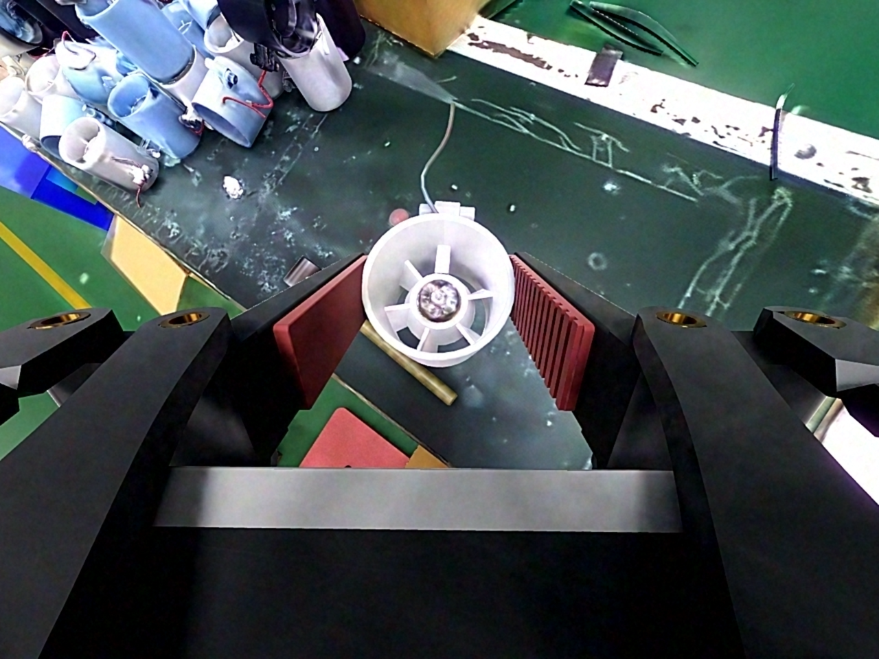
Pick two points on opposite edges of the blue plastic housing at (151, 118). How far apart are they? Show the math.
Real size ≈ 5.6 cm
Endpoints: (134, 132), (174, 101)
Size in the image = √((174 − 134)² + (132 − 101)²) = 51 px
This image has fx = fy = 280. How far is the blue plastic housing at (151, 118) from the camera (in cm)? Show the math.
Distance = focal length × real size / size in the image = 280 × 5.6 / 51 = 30.7 cm
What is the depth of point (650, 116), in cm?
25.9
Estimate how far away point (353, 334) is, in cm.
9.5
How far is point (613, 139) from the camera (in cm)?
26.1
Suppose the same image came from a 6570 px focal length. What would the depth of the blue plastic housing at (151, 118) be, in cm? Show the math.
Distance = focal length × real size / size in the image = 6570 × 5.6 / 51 = 721.4 cm
